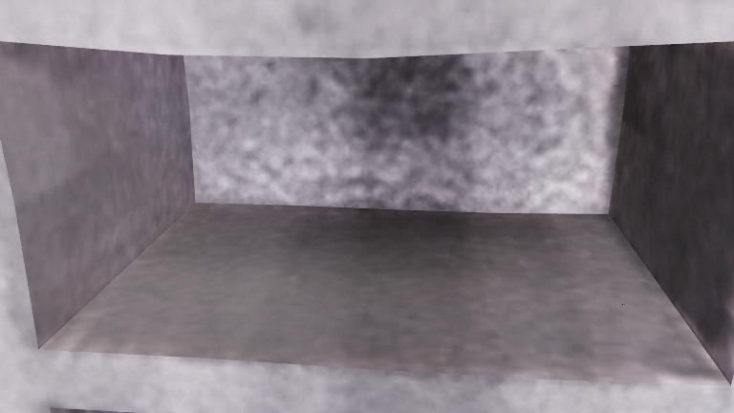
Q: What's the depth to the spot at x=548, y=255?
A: 120 mm
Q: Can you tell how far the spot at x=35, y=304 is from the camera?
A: 89 mm
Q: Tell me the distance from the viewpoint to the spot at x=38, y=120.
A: 88 mm
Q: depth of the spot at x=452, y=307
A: 102 mm
